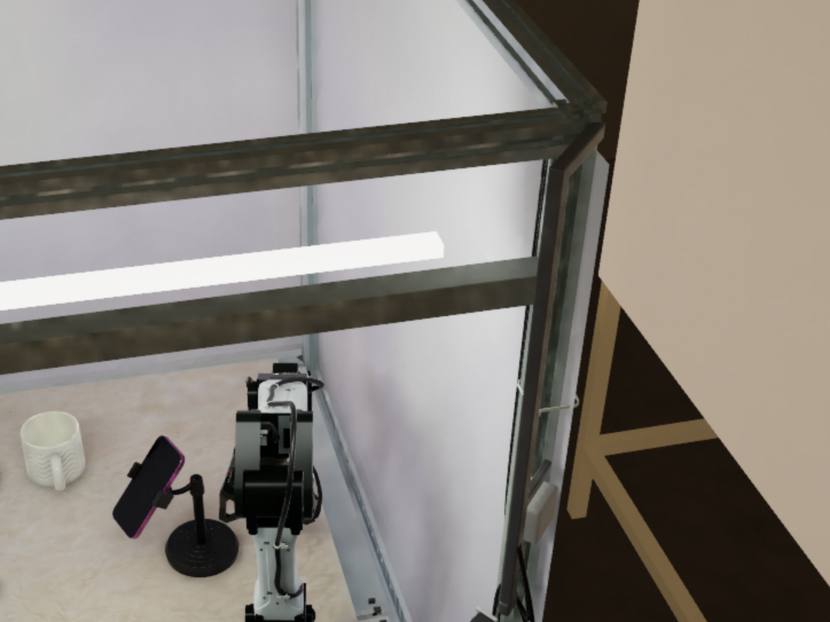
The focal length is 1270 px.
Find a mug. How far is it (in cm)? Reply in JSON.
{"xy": [44, 439], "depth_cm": 213.5}
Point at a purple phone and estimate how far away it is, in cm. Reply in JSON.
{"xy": [167, 462], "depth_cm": 181.9}
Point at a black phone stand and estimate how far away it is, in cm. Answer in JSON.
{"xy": [214, 540], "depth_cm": 194.6}
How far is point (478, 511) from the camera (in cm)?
147.0
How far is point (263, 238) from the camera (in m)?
2.24
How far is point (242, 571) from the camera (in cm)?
192.1
